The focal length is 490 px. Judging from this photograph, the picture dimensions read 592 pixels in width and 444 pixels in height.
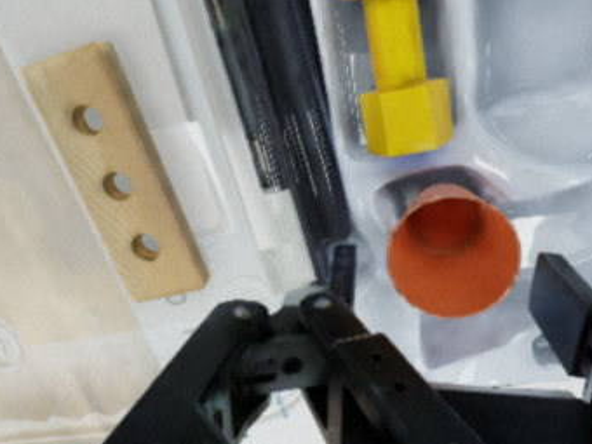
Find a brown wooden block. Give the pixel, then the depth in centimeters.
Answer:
(91, 169), 21.8 centimeters

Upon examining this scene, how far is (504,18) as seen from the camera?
0.167m

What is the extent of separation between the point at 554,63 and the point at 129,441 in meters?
0.174

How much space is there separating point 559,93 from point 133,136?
166mm

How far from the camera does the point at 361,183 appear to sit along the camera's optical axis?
17.3cm

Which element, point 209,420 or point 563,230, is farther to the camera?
point 563,230

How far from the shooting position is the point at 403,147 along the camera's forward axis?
149 mm

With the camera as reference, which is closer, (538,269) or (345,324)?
(345,324)

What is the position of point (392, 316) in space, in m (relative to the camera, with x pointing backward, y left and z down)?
(-0.180, -0.036, 0.035)

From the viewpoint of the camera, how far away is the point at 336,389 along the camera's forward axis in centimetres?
10.0

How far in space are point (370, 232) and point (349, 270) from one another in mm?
31

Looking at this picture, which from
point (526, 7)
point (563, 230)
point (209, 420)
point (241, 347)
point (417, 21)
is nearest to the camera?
point (209, 420)

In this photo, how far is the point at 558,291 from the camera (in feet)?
0.457

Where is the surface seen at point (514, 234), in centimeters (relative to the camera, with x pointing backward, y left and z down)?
(-14.2, -6.6, 0.4)

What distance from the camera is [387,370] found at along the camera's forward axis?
91 millimetres

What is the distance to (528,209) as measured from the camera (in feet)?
0.609

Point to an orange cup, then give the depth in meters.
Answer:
(453, 228), 0.197 meters

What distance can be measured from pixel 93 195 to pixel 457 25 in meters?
0.165

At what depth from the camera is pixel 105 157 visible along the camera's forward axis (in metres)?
0.215
